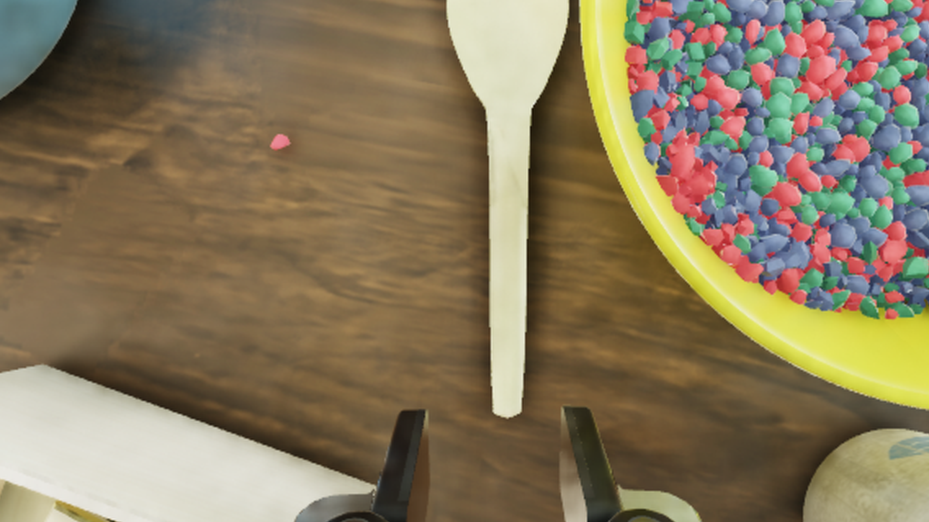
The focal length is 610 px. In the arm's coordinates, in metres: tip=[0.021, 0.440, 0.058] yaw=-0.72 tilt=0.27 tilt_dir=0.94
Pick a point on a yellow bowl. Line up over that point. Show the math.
Yellow bowl: pixel (928, 362)
Where the gripper would land: (496, 393)
Error right in the image ≈ 0.101 m
Error up in the image ≈ 0.018 m
Image right, in the arm's axes = (cos(yaw), sin(yaw)) = (cos(-0.72), sin(-0.72)) = (0.752, -0.659)
Image up, in the arm's axes = (-sin(yaw), cos(yaw)) = (0.659, 0.752)
Move = error right × image right + error up × image up = 0.101 × (0.752, -0.659) + 0.018 × (0.659, 0.752) = (0.088, -0.053) m
Target = tip + move = (0.021, 0.440) + (0.088, -0.053) = (0.109, 0.387) m
Distance to move = √(0.088² + (-0.053)²) = 0.103 m
Lined up already (within 0.02 m)? 0.103 ≥ 0.02, so no
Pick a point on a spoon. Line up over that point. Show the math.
Spoon: pixel (532, 28)
Where the gripper would land: (496, 393)
Error right in the image ≈ 0.011 m
Error up in the image ≈ 0.116 m
Image right, in the arm's axes = (cos(yaw), sin(yaw)) = (cos(-0.72), sin(-0.72)) = (0.752, -0.659)
Image up, in the arm's axes = (-sin(yaw), cos(yaw)) = (0.659, 0.752)
Move = error right × image right + error up × image up = 0.011 × (0.752, -0.659) + 0.116 × (0.659, 0.752) = (0.085, 0.080) m
Target = tip + move = (0.021, 0.440) + (0.085, 0.080) = (0.106, 0.520) m
Distance to move = √(0.085² + 0.080²) = 0.117 m
Lined up already (within 0.02 m)? 0.117 ≥ 0.02, so no
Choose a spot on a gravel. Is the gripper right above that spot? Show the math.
Gravel: pixel (869, 25)
Where the gripper would land: (496, 393)
Error right in the image ≈ 0.106 m
Error up in the image ≈ 0.109 m
Image right, in the arm's axes = (cos(yaw), sin(yaw)) = (cos(-0.72), sin(-0.72)) = (0.752, -0.659)
Image up, in the arm's axes = (-sin(yaw), cos(yaw)) = (0.659, 0.752)
Move = error right × image right + error up × image up = 0.106 × (0.752, -0.659) + 0.109 × (0.659, 0.752) = (0.152, 0.012) m
Target = tip + move = (0.021, 0.440) + (0.152, 0.012) = (0.173, 0.452) m
Distance to move = √(0.152² + 0.012²) = 0.152 m
Lined up (within 0.02 m)? 0.152 ≥ 0.02, so no
